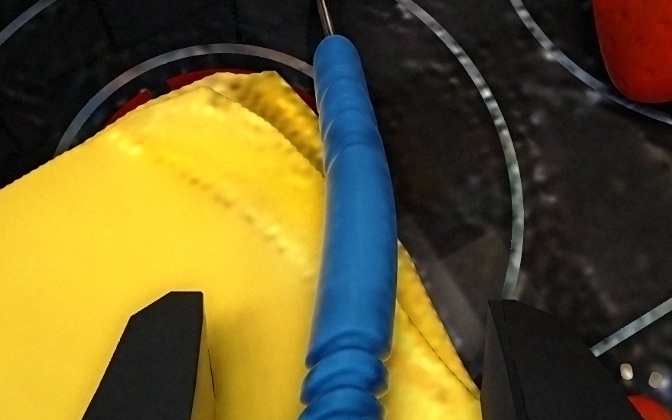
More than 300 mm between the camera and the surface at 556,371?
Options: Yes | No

No

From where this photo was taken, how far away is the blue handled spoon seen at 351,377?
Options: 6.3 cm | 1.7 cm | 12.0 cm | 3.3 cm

12.0 cm

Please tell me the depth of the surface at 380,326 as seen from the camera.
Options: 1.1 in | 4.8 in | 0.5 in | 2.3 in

4.8 in

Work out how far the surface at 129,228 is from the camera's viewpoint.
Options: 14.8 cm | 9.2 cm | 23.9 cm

14.8 cm

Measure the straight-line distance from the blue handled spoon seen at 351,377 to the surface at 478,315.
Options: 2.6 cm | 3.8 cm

3.8 cm

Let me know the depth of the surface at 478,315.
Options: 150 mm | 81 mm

150 mm

